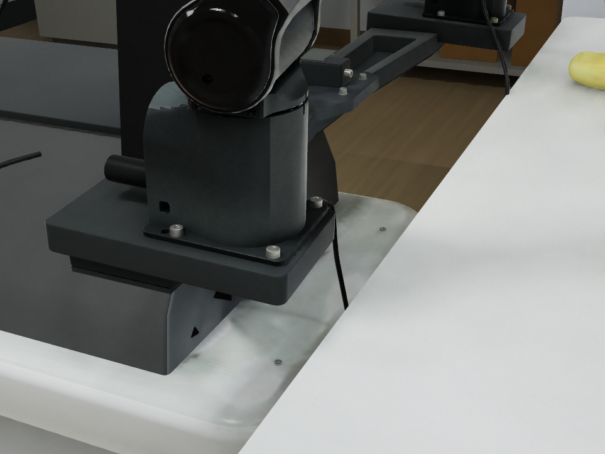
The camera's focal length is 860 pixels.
Taking pixel (114, 275) as the reference, the yellow plush banana located at (587, 69) is farther away by 39.1 cm.
Measured from the camera, the farther of pixel (384, 288) and pixel (195, 253) is pixel (384, 288).
Along the optical axis, pixel (568, 125) is offset behind pixel (430, 375) by 36.2 cm.
